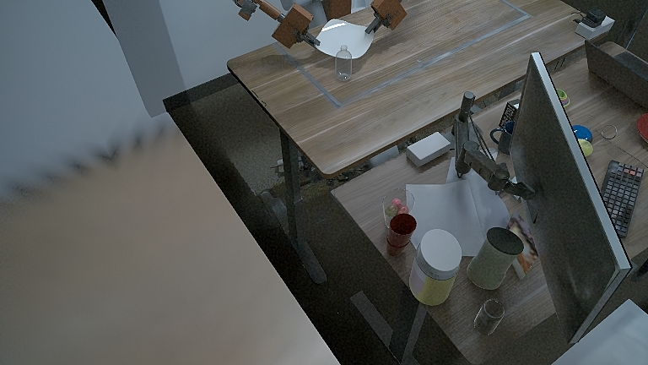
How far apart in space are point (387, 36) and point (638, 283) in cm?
164.2

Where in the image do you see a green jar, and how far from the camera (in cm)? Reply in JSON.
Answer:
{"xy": [500, 254], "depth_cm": 122.4}

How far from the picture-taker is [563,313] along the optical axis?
3.698 feet

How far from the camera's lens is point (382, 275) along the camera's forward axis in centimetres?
231.3

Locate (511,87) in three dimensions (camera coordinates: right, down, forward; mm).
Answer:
(1024, -518, 2635)

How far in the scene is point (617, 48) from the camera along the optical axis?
2074 millimetres

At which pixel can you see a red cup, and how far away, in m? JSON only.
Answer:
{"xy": [397, 242], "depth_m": 1.375}

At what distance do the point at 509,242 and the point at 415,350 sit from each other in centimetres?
103.7

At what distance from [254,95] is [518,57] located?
3.534 ft

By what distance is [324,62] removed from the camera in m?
1.954

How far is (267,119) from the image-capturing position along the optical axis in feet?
9.877

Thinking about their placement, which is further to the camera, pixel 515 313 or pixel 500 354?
pixel 500 354

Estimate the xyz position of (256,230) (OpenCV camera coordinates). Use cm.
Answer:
(-35.0, 24.6, 248.8)

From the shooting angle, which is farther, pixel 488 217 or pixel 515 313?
pixel 488 217

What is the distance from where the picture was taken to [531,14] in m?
2.154

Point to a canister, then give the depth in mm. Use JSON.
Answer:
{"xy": [425, 277], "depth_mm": 1236}

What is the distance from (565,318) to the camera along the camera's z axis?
1118 millimetres

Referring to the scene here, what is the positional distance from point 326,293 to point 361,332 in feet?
0.794

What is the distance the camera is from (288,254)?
7.853 feet

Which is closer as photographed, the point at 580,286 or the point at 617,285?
the point at 617,285

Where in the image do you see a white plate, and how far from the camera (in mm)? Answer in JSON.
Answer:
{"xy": [358, 46], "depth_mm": 1942}
